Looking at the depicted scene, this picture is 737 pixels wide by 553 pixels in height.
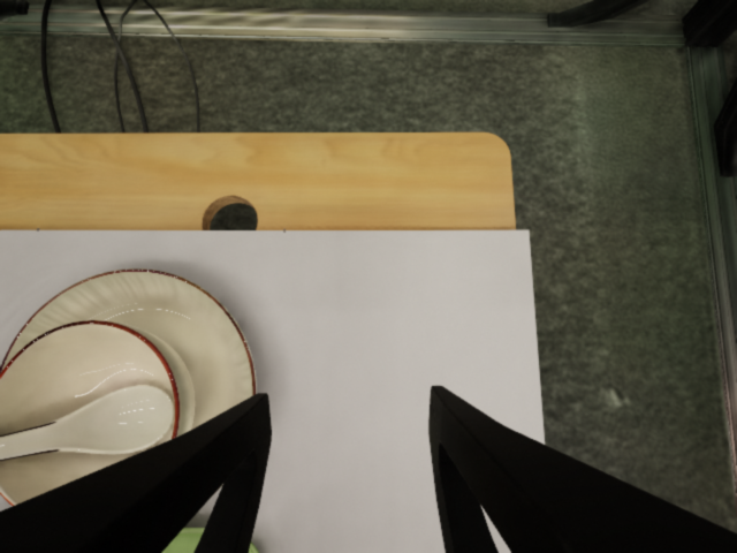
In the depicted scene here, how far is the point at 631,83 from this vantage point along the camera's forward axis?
1.054 m

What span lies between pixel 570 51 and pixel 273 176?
1034mm

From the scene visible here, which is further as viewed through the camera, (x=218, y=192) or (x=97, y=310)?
(x=218, y=192)

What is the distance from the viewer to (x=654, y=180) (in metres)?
1.003

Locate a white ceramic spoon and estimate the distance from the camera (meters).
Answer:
(124, 419), 0.293 meters

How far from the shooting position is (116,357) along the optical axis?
30.2 cm

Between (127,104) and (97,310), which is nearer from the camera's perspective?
(97,310)

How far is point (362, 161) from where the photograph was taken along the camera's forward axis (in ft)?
1.248

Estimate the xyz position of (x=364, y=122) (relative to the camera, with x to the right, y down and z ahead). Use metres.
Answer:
(-0.010, -0.376, 1.040)

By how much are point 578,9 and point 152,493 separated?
1292mm

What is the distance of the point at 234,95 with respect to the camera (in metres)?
1.058

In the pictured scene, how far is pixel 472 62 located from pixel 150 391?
107.4cm

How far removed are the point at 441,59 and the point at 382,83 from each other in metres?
0.163

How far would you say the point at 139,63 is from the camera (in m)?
1.078

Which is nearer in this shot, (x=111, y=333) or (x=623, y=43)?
(x=111, y=333)

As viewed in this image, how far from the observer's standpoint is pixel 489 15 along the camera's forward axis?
3.522 feet

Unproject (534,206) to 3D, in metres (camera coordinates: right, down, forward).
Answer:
(0.389, -0.163, 0.993)

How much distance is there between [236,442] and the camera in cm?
8.4
